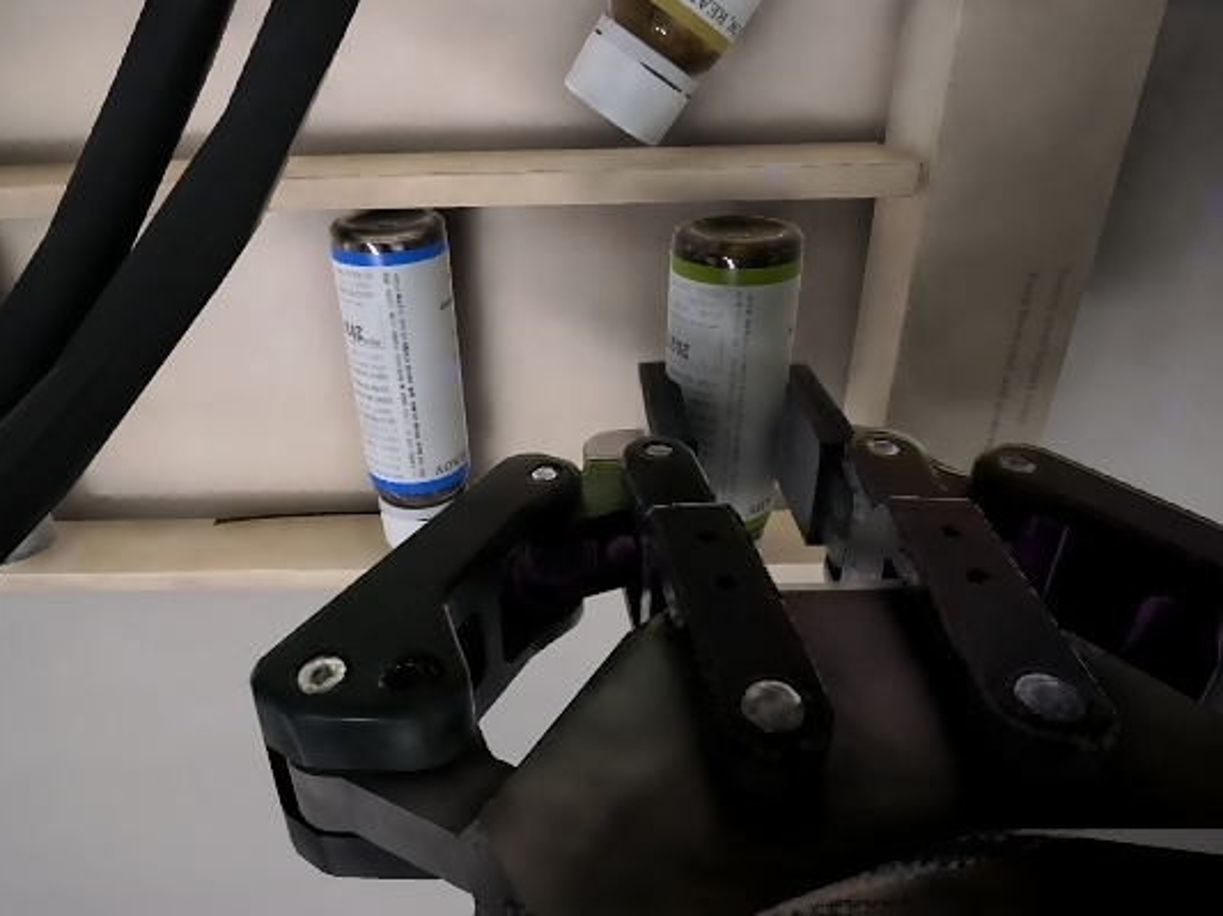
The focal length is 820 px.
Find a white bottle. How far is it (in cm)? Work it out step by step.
Location: (421, 432)
Edge pixels: (351, 369), (458, 358)
Apparent size = √((458 - 351)² + (369 - 358)²) = 108 px
Physical size ≈ 2.3 cm
Depth = focal length × physical size / apparent size = 820 × 2.3 / 108 = 17.5 cm
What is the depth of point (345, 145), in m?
0.173
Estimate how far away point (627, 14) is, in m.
0.142
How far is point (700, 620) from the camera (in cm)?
8.7
